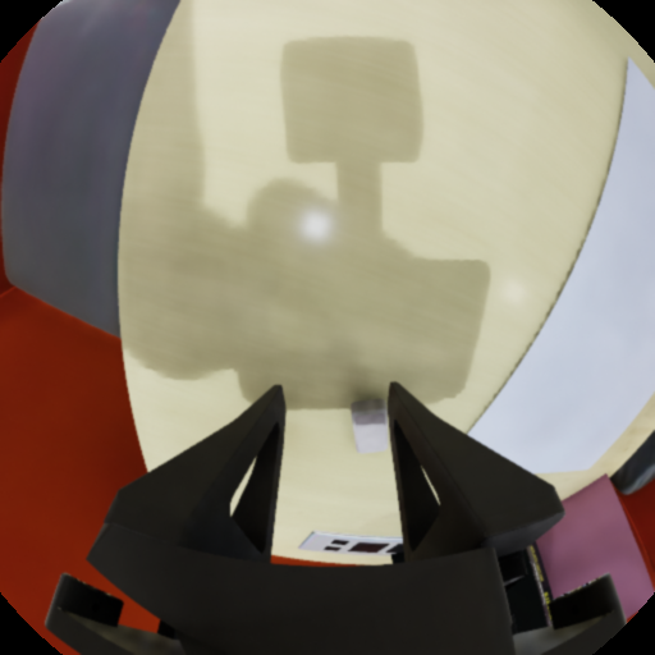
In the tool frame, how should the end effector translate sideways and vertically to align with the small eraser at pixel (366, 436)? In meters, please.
0.016 m to the right / 0.035 m down
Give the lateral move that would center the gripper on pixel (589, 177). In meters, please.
0.112 m to the right
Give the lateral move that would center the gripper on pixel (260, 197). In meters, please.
0.028 m to the left
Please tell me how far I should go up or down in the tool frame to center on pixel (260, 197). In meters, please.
0.073 m up
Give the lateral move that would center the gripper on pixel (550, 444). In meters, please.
0.165 m to the right
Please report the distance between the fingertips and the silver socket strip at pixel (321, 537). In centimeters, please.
21.3 cm
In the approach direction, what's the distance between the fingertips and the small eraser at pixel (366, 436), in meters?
0.007 m
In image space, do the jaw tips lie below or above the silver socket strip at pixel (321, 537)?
above
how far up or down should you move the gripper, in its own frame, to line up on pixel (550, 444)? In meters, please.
0.077 m down
